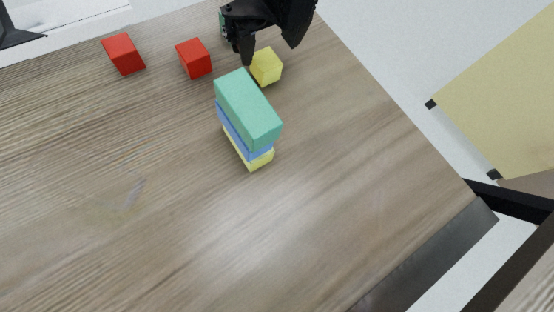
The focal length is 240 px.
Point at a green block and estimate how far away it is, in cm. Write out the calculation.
Pixel: (231, 97)
Edges: (225, 74), (270, 142)
Apparent size = √((270 − 225)² + (142 − 74)²) = 82 px
Physical size ≈ 6.6 cm
Distance = focal length × physical size / apparent size = 240 × 6.6 / 82 = 19.3 cm
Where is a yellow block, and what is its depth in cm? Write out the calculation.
Pixel: (262, 67)
Edges: (255, 51), (275, 80)
Apparent size = √((275 − 255)² + (80 − 51)²) = 35 px
Physical size ≈ 4.1 cm
Distance = focal length × physical size / apparent size = 240 × 4.1 / 35 = 28.1 cm
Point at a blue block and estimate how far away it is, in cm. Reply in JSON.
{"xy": [228, 128], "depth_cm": 22.5}
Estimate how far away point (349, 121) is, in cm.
29.4
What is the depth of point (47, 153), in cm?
24.0
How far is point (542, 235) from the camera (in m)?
0.14
